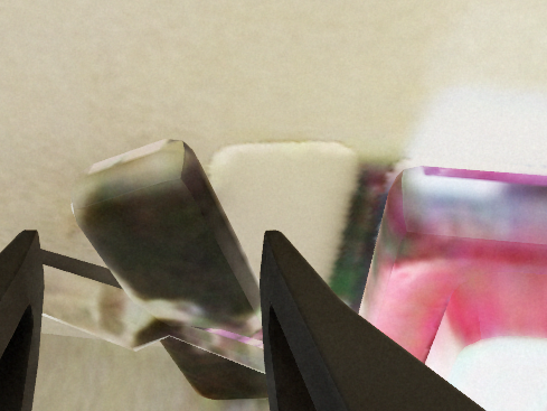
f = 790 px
Query: The gripper needs to line up with the point at column 257, row 202; what side-to-side move does that take?
Options: 2.1 centimetres left | 2.1 centimetres right
Result: 2.1 centimetres right
Query: find the forward offset of the point at column 257, row 202 from the fingertips along the gripper's pointing direction
(Unit: centimetres)
Result: 0.8 centimetres.
